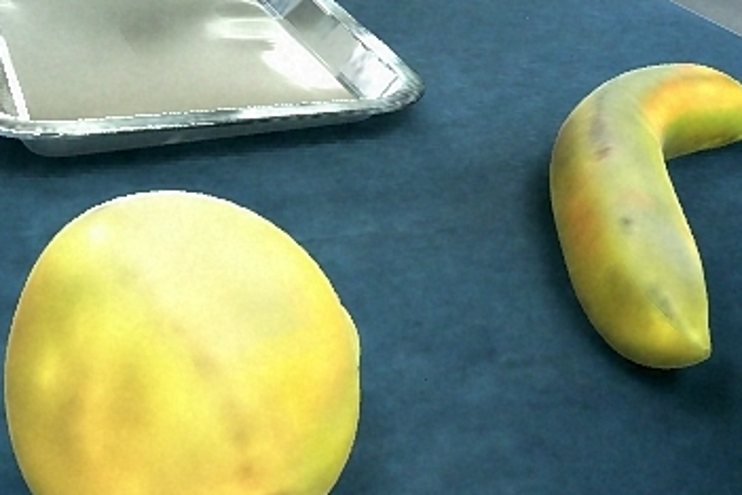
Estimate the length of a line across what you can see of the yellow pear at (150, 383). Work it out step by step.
Real span ≈ 6.9 cm
Opposite edges: (4, 383), (359, 383)
Apparent span = 359 - 4 = 355 px
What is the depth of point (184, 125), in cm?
31.9
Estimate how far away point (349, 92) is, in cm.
39.0
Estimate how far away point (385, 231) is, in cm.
30.2
